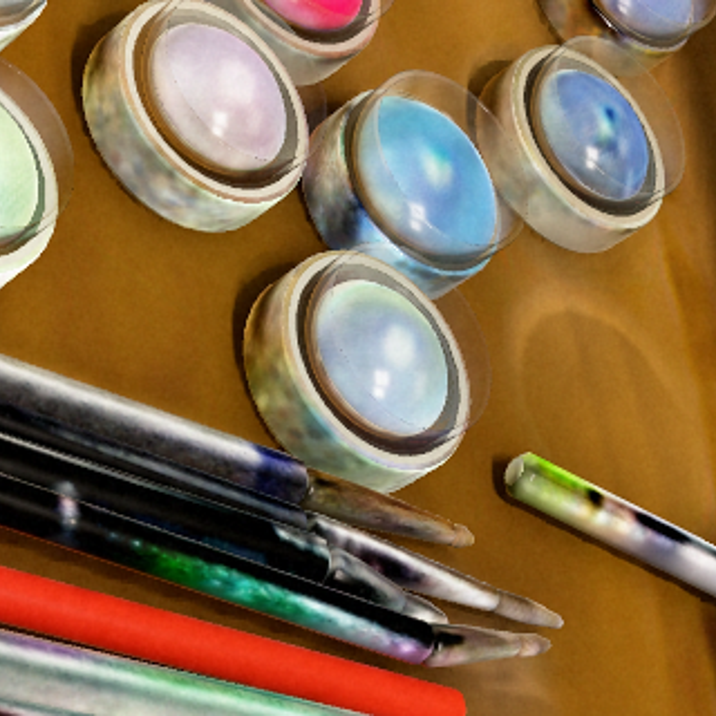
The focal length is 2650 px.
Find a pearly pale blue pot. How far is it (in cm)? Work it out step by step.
Pixel: (397, 327)
Endpoints: (333, 259), (452, 438)
Size in the image = sqrt((452 - 333)^2 + (438 - 259)^2) = 215 px
True size ≈ 3.4 cm
Depth = focal length * true size / size in the image = 2650 * 3.4 / 215 = 41.9 cm
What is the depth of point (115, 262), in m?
0.414
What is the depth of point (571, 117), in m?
0.482
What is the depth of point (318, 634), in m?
0.408
